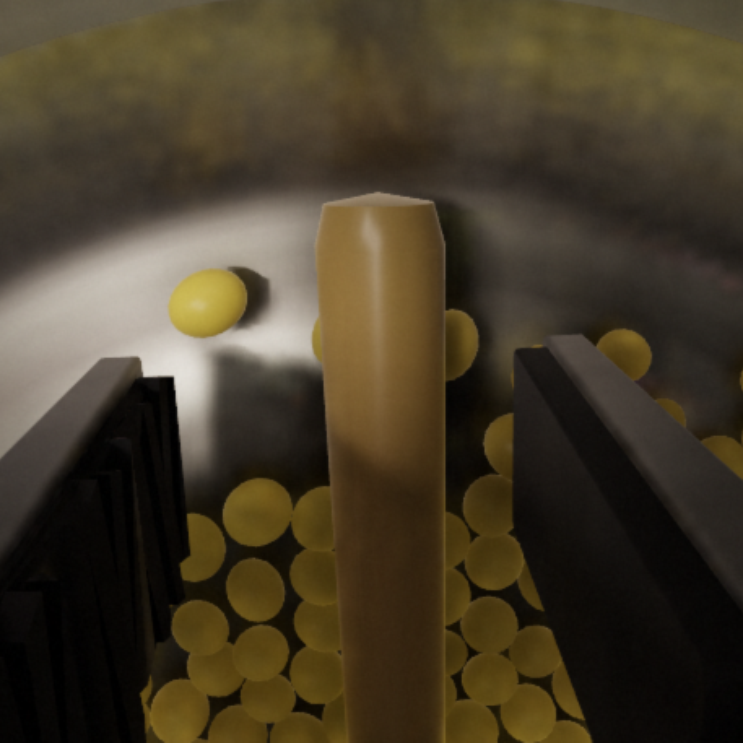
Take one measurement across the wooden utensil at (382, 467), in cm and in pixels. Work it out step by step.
Real span: about 1.1 cm
Edges: (328, 467), (445, 467)
Span in pixels = 445 - 328 = 117 px
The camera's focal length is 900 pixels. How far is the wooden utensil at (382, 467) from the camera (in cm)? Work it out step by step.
Depth = focal length * real span / span in pixels = 900 * 1.1 / 117 = 8.5 cm
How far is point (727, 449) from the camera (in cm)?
10.0
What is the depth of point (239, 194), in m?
0.096
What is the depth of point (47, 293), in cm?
9.8
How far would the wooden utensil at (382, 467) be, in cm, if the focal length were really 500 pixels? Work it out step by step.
Depth = focal length * real span / span in pixels = 500 * 1.1 / 117 = 4.7 cm
